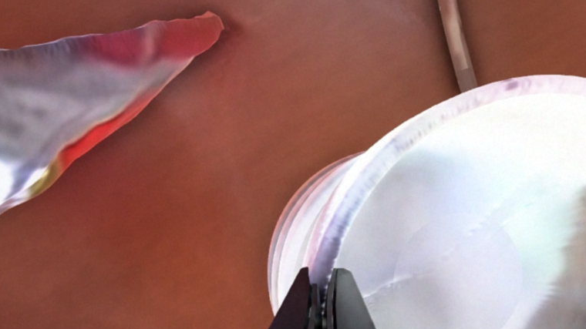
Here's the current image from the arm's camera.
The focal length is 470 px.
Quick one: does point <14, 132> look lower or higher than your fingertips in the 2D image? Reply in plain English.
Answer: In the 2D image, point <14, 132> appears higher than the fingertips.
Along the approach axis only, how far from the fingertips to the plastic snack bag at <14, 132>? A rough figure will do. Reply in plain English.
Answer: In the gripper's forward direction, the gap from the tips to the plastic snack bag at <14, 132> measures 3 in.
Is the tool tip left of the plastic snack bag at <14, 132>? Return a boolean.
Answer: false
